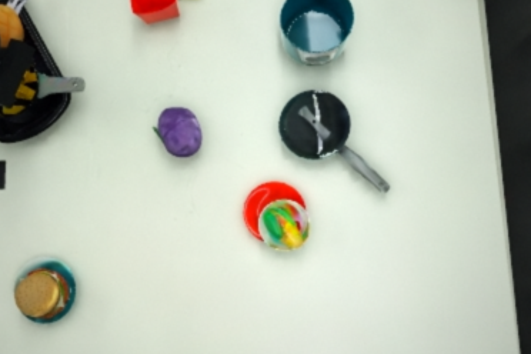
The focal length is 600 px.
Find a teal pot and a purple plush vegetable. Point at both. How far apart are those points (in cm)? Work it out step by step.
Teal pot: pixel (317, 16), depth ≈ 101.0 cm
Purple plush vegetable: pixel (184, 136), depth ≈ 94.6 cm
Offset in the image plane ≈ 30.0 cm
Depth offset = 101.0 - 94.6 = 6.4 cm
Distance = √(offset in the image plane² + depth offset²) = √(30.0² + 6.4²) = 30.7 cm
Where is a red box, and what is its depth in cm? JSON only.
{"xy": [157, 6], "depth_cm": 102.8}
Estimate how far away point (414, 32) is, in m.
0.99
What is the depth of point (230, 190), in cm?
98.8
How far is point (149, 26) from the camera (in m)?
1.04
